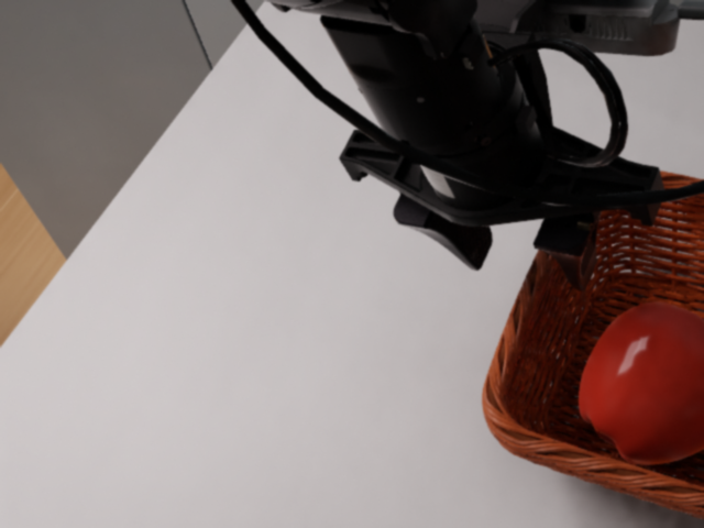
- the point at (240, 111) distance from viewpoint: 0.835 meters
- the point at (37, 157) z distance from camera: 1.391 meters
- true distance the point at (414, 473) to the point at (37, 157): 0.929 meters
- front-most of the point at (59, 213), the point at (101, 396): the point at (101, 396)
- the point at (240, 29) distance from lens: 1.081 meters
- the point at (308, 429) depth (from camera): 0.646 meters
